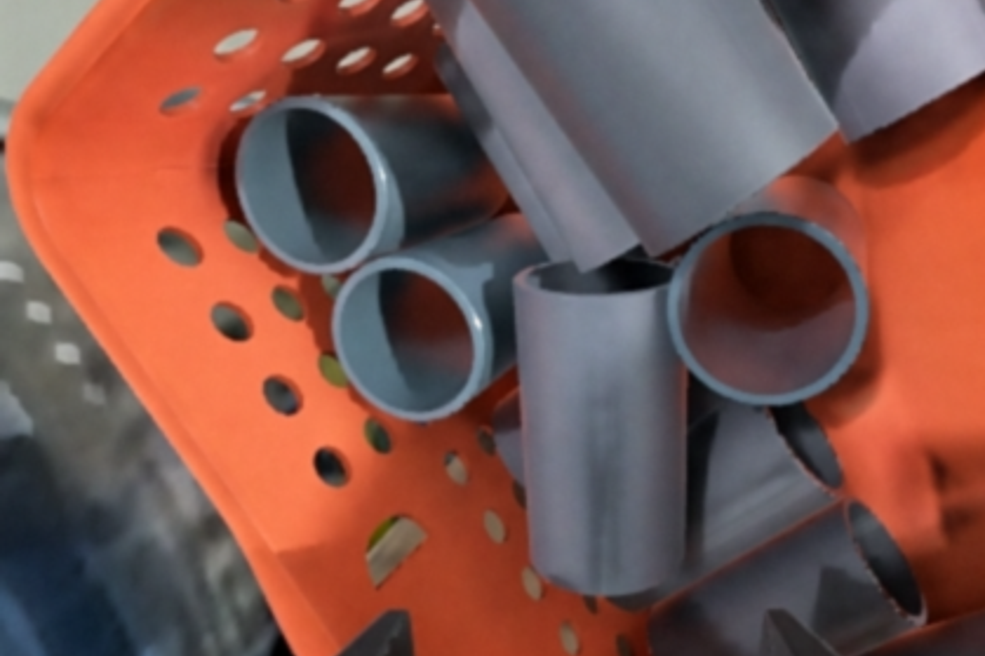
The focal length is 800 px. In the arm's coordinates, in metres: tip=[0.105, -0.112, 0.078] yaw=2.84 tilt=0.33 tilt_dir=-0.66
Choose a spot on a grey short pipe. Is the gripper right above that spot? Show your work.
Grey short pipe: at (595, 480)
Where the gripper would land: (655, 506)
Error right in the picture ≈ -0.009 m
Error up in the picture ≈ 0.007 m
Picture right, in the arm's axes = (cos(yaw), sin(yaw)) = (cos(2.84), sin(2.84)) = (-0.955, 0.297)
Picture up, in the arm's axes = (-sin(yaw), cos(yaw)) = (-0.297, -0.955)
Move = error right * picture right + error up * picture up = -0.009 * (-0.955, 0.297) + 0.007 * (-0.297, -0.955) = (0.007, -0.009) m
Target = tip + move = (0.105, -0.112) + (0.007, -0.009) = (0.112, -0.121) m
Distance to move = sqrt(0.007^2 + (-0.009)^2) = 0.011 m
Lined up (within 0.02 m)? 0.011 < 0.02, so yes
